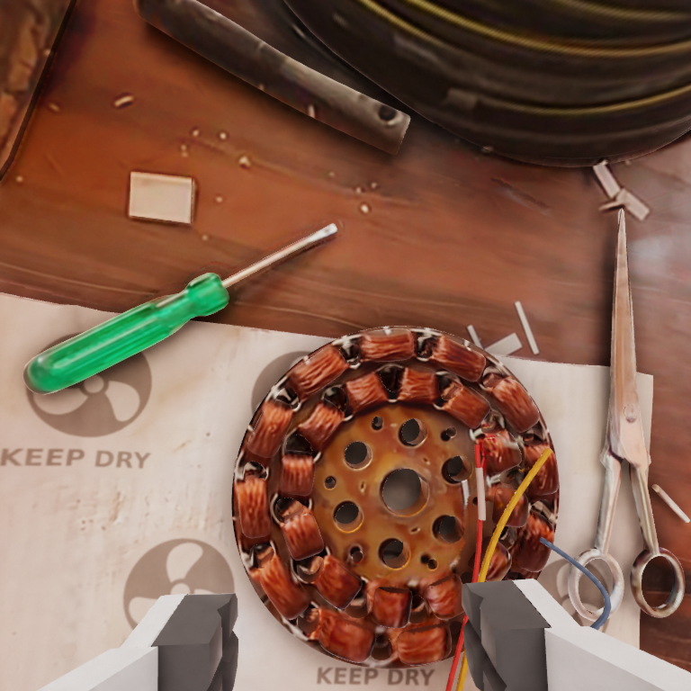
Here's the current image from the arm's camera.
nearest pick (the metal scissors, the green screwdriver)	the green screwdriver
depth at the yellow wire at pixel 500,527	0.14 metres
